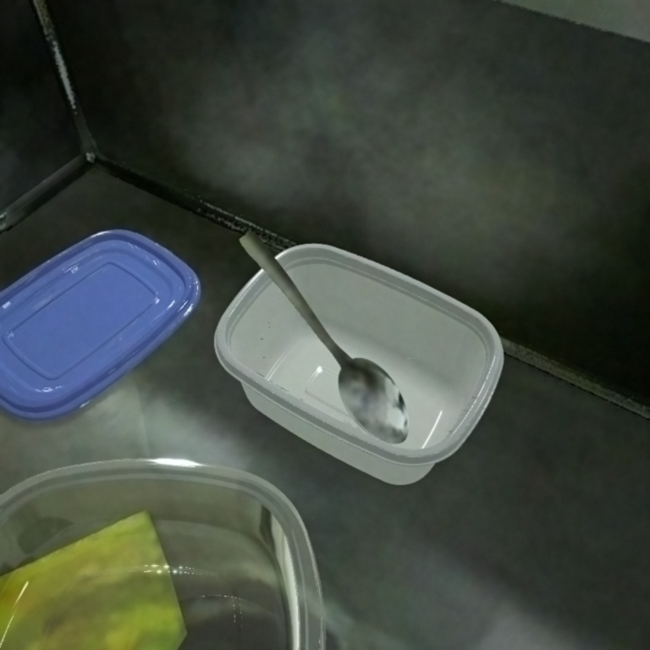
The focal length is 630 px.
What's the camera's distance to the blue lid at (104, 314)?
The camera's distance to the blue lid at (104, 314) comes out to 17.6 inches.

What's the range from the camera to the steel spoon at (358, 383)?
The camera is separated from the steel spoon at (358, 383) by 14.9 inches.

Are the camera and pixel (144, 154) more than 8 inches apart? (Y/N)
Y

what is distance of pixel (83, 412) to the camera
The camera's distance to pixel (83, 412) comes out to 15.9 inches.

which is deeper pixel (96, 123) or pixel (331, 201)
Of pixel (96, 123) and pixel (331, 201), the one farther from the camera is pixel (96, 123).

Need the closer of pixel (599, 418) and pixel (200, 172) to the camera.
Between pixel (599, 418) and pixel (200, 172), the one that comes first in depth is pixel (599, 418).

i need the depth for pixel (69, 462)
From where the picture was taken, pixel (69, 462) is about 15.1 inches away.

